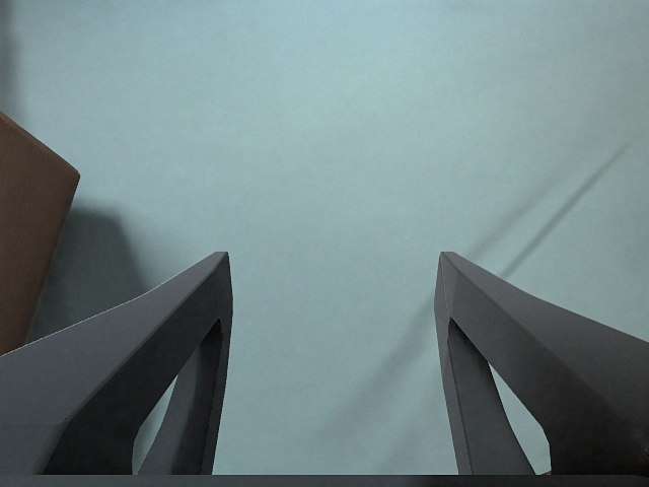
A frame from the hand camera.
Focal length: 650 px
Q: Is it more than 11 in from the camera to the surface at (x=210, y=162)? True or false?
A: true
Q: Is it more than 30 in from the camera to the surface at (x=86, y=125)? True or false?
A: false
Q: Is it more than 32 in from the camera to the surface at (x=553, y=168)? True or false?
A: false
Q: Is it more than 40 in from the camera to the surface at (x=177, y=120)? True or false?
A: false
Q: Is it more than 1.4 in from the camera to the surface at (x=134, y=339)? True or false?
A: true
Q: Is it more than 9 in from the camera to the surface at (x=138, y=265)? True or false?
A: true
